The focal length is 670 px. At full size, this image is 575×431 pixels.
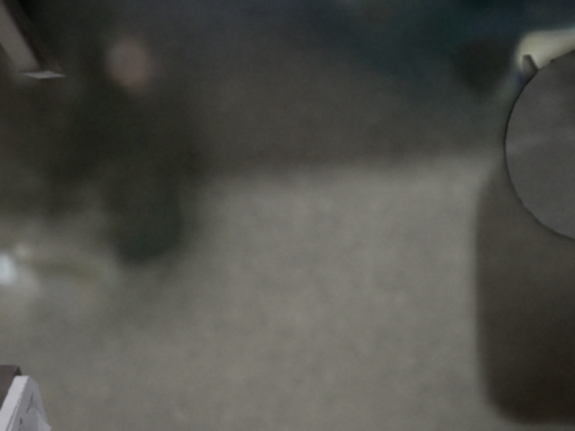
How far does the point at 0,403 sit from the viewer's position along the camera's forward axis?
0.315 ft

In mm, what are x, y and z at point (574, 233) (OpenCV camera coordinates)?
(396, 25, 918)

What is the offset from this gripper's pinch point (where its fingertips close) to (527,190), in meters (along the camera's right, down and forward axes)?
(0.324, -0.064, 0.805)

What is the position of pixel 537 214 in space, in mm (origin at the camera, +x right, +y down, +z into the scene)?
(345, -1, 916)

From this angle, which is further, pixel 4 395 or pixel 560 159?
pixel 560 159

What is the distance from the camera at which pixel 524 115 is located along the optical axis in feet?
2.95

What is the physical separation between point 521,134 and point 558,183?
0.08 m

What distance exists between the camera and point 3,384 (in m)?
0.10

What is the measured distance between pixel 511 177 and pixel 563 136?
0.281 ft

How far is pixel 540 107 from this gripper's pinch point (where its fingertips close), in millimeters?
874

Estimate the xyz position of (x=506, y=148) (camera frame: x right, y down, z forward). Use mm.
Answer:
(300, -91, 908)

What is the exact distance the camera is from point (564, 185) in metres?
0.90

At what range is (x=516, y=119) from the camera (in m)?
0.90

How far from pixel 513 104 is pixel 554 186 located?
12.4 centimetres

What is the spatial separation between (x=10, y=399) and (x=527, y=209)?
90.6 cm

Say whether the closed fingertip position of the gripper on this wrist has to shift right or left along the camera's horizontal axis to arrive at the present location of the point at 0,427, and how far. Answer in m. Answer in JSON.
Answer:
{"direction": "left", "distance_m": 0.044}

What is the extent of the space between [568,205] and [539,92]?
0.16 meters

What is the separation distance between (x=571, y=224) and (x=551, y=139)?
0.12 metres

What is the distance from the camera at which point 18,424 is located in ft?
0.32

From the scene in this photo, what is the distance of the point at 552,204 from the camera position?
90.7cm

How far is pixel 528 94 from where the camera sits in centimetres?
89.8

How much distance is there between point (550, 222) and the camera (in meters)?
0.92

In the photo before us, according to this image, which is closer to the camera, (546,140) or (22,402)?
(22,402)

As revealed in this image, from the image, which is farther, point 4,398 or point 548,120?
point 548,120
